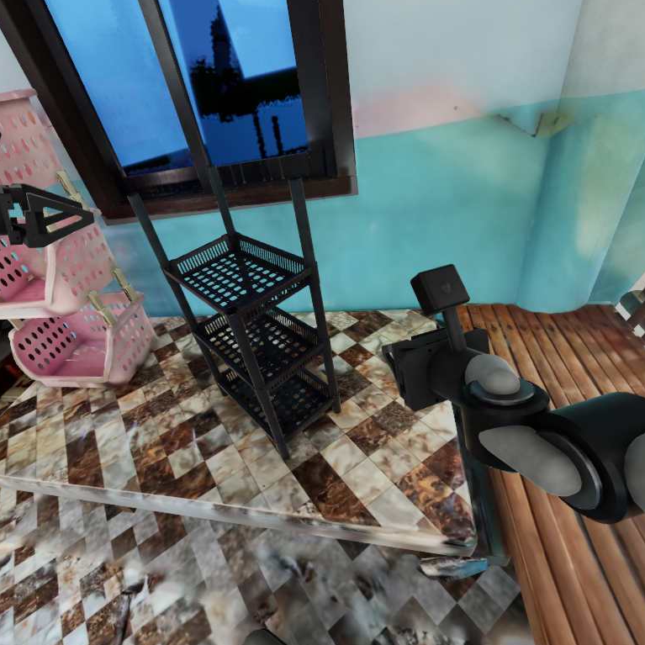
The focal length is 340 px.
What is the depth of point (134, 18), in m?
0.745
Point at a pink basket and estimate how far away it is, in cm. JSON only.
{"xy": [93, 367], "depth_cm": 103.8}
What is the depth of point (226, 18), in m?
0.679
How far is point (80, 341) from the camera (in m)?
1.147
